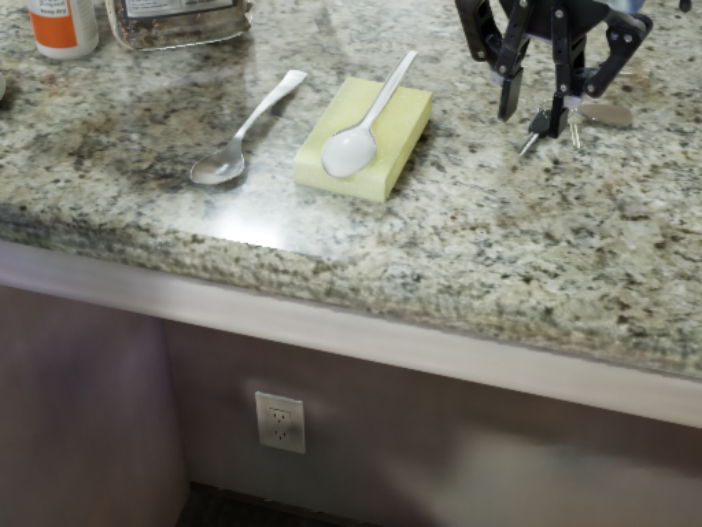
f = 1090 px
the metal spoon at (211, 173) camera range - 0.765 m
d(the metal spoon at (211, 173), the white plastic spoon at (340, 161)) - 0.094 m
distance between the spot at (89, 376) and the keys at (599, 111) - 0.723 m
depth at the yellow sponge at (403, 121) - 0.784 m
